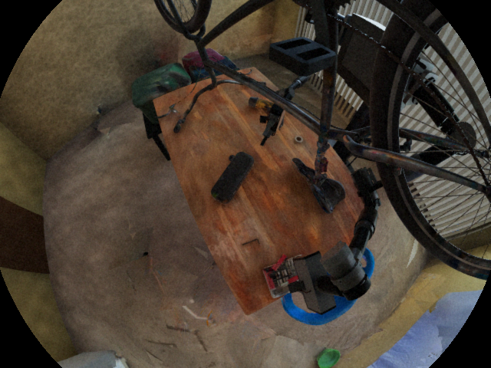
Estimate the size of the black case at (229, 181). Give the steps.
True span ≈ 22.1 cm
Edge pixels: (219, 202), (245, 153)
Span in the image = √((245 − 219)² + (202 − 153)²) = 55 px
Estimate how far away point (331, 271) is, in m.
0.228
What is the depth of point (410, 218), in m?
0.323
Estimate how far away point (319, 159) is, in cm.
56.4
